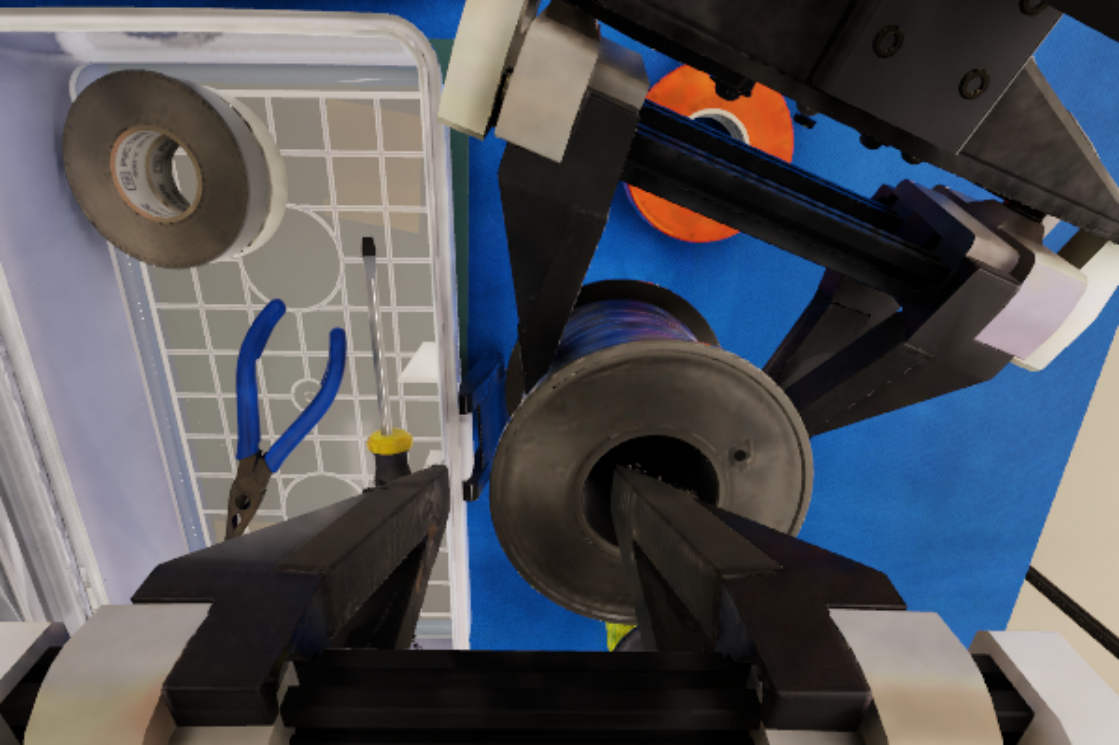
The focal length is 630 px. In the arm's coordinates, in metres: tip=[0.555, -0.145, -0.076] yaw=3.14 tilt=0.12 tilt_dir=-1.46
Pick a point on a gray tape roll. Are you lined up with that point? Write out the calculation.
Gray tape roll: pixel (116, 193)
Spot straight below the gripper: (532, 461)
Error right in the picture ≈ -0.174 m
Error up in the picture ≈ 0.061 m
Picture right, in the arm's axes = (cos(yaw), sin(yaw)) = (cos(3.14), sin(3.14)) = (-1.000, 0.002)
Picture up, in the arm's axes = (-sin(yaw), cos(yaw)) = (-0.002, -1.000)
Move = error right × picture right + error up × picture up = -0.174 × (-1.000, 0.002) + 0.061 × (-0.002, -1.000) = (0.174, -0.061) m
Goal = tip + move = (0.555, -0.145) + (0.174, -0.061) = (0.729, -0.206) m
Length of the move = √(0.174² + (-0.061)²) = 0.184 m
Lined up (within 0.02 m)? 0.184 ≥ 0.02, so no
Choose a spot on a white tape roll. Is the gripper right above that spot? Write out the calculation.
White tape roll: pixel (269, 228)
Spot straight below the gripper: (532, 461)
Error right in the picture ≈ -0.125 m
Error up in the picture ≈ 0.046 m
Picture right, in the arm's axes = (cos(yaw), sin(yaw)) = (cos(3.14), sin(3.14)) = (-1.000, 0.002)
Picture up, in the arm's axes = (-sin(yaw), cos(yaw)) = (-0.002, -1.000)
Move = error right × picture right + error up × picture up = -0.125 × (-1.000, 0.002) + 0.046 × (-0.002, -1.000) = (0.125, -0.046) m
Goal = tip + move = (0.555, -0.145) + (0.125, -0.046) = (0.680, -0.191) m
Length of the move = √(0.125² + (-0.046)²) = 0.133 m
Lined up (within 0.02 m)? 0.133 ≥ 0.02, so no
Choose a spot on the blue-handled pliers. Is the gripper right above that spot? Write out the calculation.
Blue-handled pliers: pixel (247, 443)
Spot straight below the gripper: (532, 461)
Error right in the picture ≈ -0.153 m
Error up in the picture ≈ -0.063 m (measured parallel to the ground, though from here the point appears above the landing spot)
Picture right, in the arm's axes = (cos(yaw), sin(yaw)) = (cos(3.14), sin(3.14)) = (-1.000, 0.002)
Picture up, in the arm's axes = (-sin(yaw), cos(yaw)) = (-0.002, -1.000)
Move = error right × picture right + error up × picture up = -0.153 × (-1.000, 0.002) + (-0.063) × (-0.002, -1.000) = (0.153, 0.063) m
Goal = tip + move = (0.555, -0.145) + (0.153, 0.063) = (0.708, -0.082) m
Length of the move = √(0.153² + 0.063²) = 0.165 m
Lined up (within 0.02 m)? 0.165 ≥ 0.02, so no
